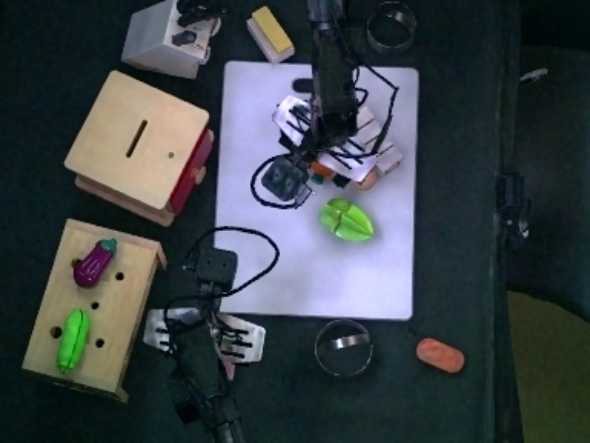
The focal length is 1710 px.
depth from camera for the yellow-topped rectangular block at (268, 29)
2.41m
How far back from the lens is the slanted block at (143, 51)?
2.36m
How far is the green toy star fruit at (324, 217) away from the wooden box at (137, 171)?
0.27m
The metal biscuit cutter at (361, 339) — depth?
2.27m
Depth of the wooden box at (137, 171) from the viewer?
2.29m
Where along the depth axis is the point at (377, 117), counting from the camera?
2.41m
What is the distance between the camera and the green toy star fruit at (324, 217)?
2.34m
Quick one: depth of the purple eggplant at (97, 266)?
2.21m
